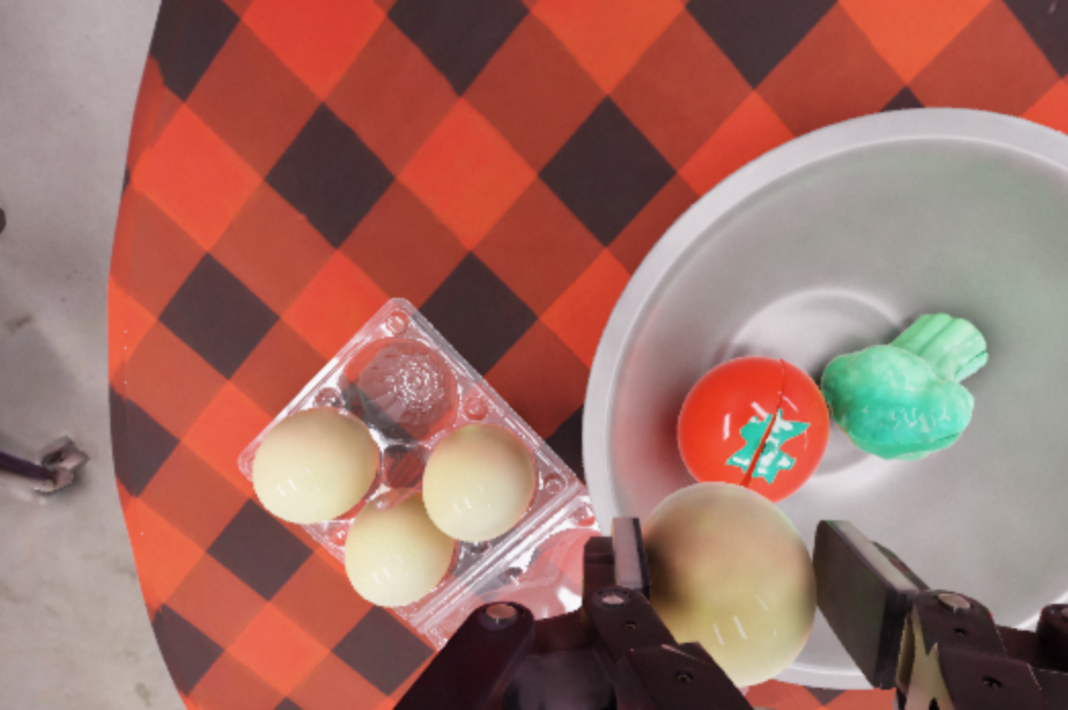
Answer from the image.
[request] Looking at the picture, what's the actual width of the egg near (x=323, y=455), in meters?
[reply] Somewhere near 0.044 meters.
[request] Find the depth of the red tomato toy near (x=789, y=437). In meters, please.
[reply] That's 0.252 meters.
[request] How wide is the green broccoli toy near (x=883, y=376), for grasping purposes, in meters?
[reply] Probably around 0.055 meters.
